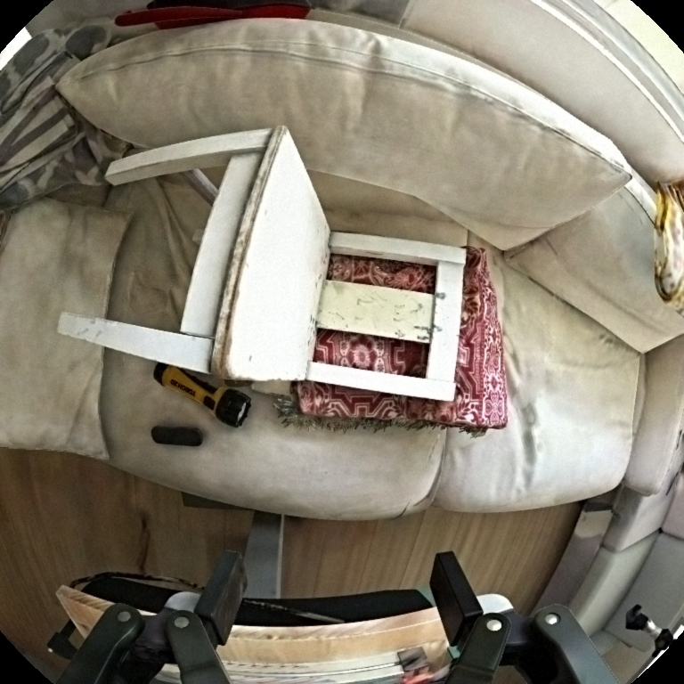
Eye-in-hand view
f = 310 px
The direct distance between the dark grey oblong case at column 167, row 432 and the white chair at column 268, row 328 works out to 37.0 centimeters.
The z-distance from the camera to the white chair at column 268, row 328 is 32.1 centimeters.
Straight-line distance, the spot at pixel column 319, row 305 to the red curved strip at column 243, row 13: 48.9 centimeters.
